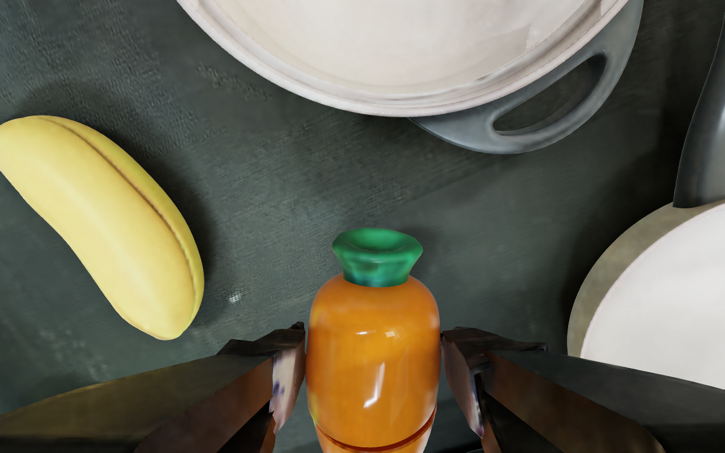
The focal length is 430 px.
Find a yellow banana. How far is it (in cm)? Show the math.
Location: (122, 205)
Endpoints: (28, 116), (194, 316)
Apparent size = √((194 − 28)² + (316 − 116)²) = 260 px
True size ≈ 8.1 cm
Depth = focal length × true size / apparent size = 430 × 8.1 / 260 = 13.4 cm
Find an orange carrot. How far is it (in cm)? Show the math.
Location: (389, 315)
Endpoints: (367, 447), (381, 228)
Apparent size = √((381 − 367)² + (447 − 228)²) = 219 px
True size ≈ 5.3 cm
Depth = focal length × true size / apparent size = 430 × 5.3 / 219 = 10.4 cm
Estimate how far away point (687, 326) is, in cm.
17.5
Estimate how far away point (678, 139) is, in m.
0.15
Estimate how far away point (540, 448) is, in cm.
8.6
